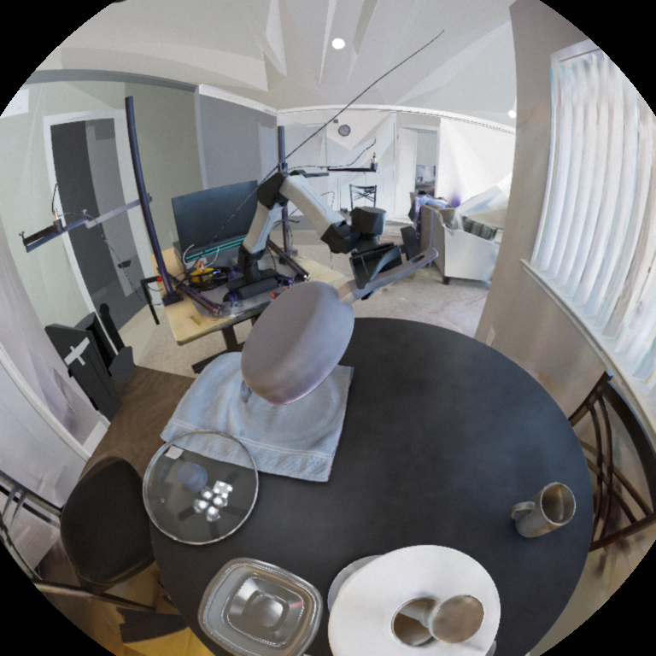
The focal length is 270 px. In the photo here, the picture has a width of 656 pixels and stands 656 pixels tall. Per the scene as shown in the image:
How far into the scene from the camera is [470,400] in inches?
24.11

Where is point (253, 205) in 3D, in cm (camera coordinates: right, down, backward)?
(-34.9, -57.2, -113.5)

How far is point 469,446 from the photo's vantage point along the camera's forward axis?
0.506 metres

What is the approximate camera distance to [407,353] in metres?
0.772

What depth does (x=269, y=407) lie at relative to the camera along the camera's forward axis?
0.613 metres

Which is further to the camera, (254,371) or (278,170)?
(278,170)

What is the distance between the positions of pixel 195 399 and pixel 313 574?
1.623 ft

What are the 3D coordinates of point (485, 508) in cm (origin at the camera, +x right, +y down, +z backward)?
(31.0, 35.5, -38.1)

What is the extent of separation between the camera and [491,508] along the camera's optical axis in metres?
0.378

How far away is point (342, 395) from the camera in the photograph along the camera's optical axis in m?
0.641

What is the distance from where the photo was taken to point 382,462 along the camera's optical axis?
49.7 centimetres

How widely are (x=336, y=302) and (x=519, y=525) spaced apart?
1.823 feet

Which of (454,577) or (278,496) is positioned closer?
(454,577)

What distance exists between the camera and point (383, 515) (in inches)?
15.89

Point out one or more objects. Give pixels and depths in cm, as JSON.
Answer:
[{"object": "grey mug", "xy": [559, 509], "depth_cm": 28.8}, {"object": "lid", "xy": [202, 477], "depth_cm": 41.8}, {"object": "clear plastic container", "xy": [240, 592], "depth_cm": 27.6}, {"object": "cookware", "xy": [289, 325], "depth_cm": 46.2}, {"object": "chair", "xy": [118, 539], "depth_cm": 46.3}, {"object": "paper towel holder", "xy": [426, 612], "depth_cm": 9.7}]

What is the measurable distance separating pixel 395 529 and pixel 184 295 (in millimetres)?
1054

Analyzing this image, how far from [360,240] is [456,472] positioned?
1.803ft

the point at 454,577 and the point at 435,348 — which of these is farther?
the point at 435,348
